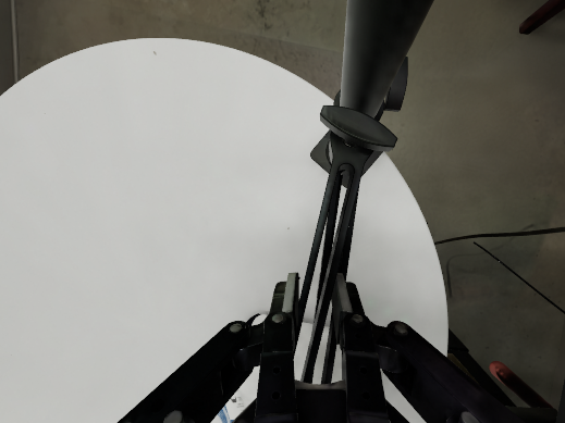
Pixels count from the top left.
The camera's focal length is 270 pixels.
The spot at 487,286 vs the spot at 348,61: is the first one farther from the camera? Answer: yes
I need to know: is the spot at 541,240 nearer the camera than the spot at 205,330 is? Answer: no
For this image, determine the depth of the spot at 422,375. Give it in cm. Just the number. Answer: 9.2
Does the spot at 293,13 appear closer to the camera than the spot at 352,346 in this picture? Answer: no
Measure the spot at 541,240 to the spot at 348,61, straight line. Give it in cm. Just the number. Answer: 127.0
